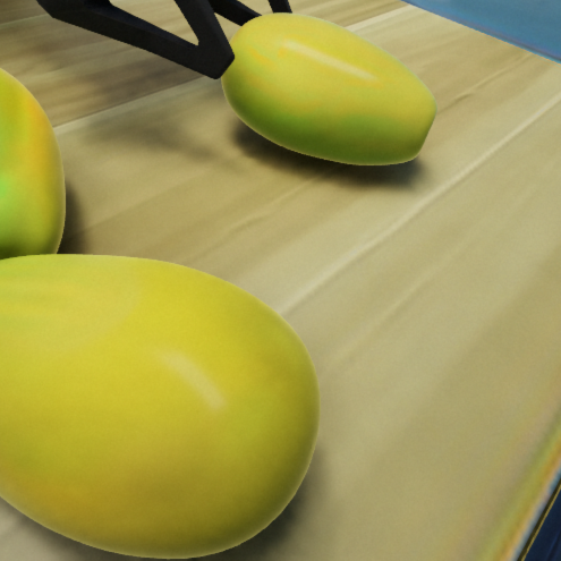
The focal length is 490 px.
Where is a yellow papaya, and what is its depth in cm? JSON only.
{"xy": [292, 92], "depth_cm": 22.5}
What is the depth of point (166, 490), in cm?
9.1
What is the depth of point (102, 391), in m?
0.094
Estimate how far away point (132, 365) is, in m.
0.096
